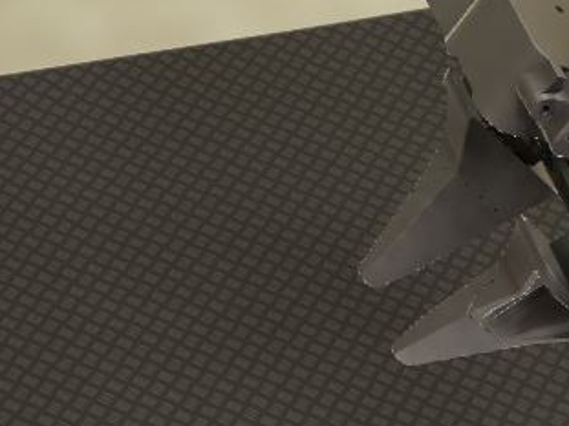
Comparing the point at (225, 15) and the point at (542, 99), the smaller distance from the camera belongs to the point at (542, 99).
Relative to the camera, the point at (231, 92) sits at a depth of 1.41 metres.
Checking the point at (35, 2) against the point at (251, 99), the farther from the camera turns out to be the point at (35, 2).
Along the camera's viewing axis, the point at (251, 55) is 1.42 metres out.
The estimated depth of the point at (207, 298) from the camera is 1.31 metres.
